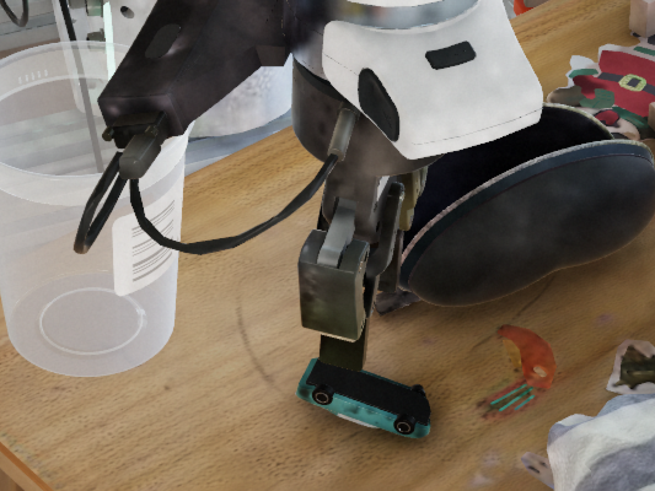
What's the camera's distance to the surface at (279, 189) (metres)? about 1.48 metres
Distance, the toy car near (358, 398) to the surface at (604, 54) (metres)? about 0.36 metres
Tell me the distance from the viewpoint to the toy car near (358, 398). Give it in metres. about 1.32 metres
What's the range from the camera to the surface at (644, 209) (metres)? about 1.40 metres
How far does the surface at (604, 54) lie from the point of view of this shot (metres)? about 1.58 metres
